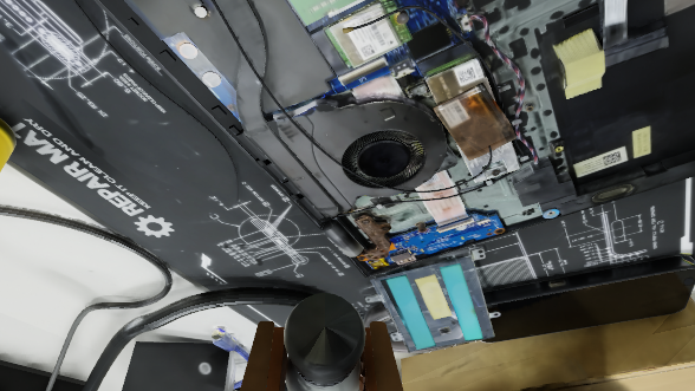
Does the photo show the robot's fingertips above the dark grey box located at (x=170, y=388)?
yes
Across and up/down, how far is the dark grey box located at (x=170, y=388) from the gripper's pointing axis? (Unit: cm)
13.6 cm left / 26.7 cm down
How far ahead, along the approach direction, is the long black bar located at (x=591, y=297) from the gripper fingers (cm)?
17.2 cm
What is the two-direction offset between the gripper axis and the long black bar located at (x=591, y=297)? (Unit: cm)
20.3 cm right / 14.7 cm down
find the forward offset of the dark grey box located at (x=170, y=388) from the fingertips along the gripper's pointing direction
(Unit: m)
0.186 m
